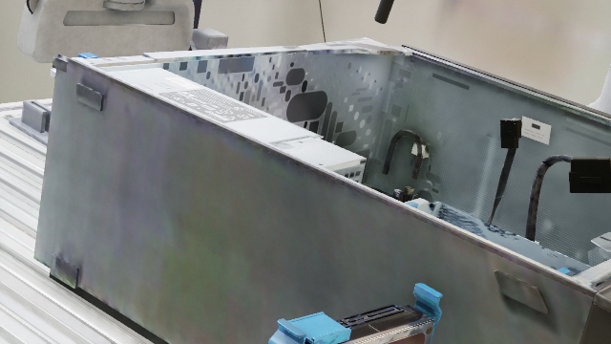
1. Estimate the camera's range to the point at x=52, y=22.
About 102.5 cm.
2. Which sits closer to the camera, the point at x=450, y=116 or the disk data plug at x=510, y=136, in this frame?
The disk data plug at x=510, y=136.
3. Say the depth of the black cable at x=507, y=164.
About 73.0 cm.
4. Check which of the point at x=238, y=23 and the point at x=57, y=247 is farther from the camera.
The point at x=238, y=23.
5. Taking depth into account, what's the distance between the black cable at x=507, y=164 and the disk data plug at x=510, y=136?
About 3.9 cm.
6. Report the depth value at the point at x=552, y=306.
About 54.6 cm.
